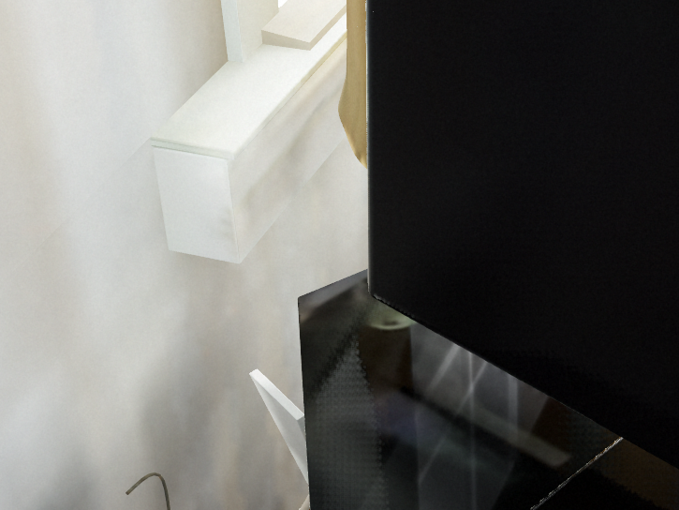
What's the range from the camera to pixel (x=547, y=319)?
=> Around 1.38 meters.
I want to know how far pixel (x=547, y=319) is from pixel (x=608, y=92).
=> Around 0.25 meters.
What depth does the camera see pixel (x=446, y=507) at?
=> Around 1.46 meters.
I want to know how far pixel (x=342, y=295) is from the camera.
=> Around 1.75 meters.
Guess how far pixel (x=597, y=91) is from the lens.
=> Around 1.23 meters.
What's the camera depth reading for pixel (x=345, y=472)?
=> Around 1.51 meters.
